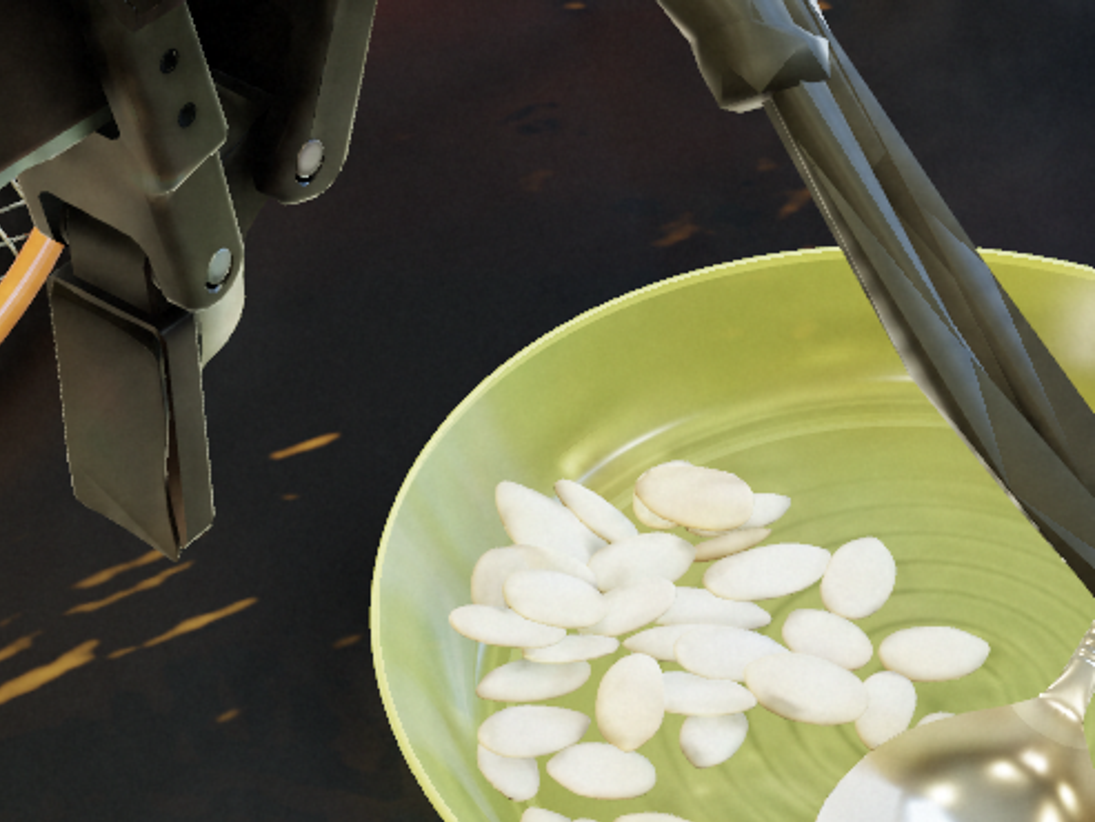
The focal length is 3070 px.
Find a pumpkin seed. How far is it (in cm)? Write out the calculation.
Location: (696, 732)
Endpoints: (679, 742), (743, 739)
Size in pixels = √((743 − 679)² + (742 − 739)²) = 64 px
Physical size ≈ 1.0 cm
Depth = focal length × physical size / size in pixels = 3070 × 1.0 / 64 = 48.0 cm
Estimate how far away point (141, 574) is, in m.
0.530
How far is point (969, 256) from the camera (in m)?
0.211
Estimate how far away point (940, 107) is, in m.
0.624
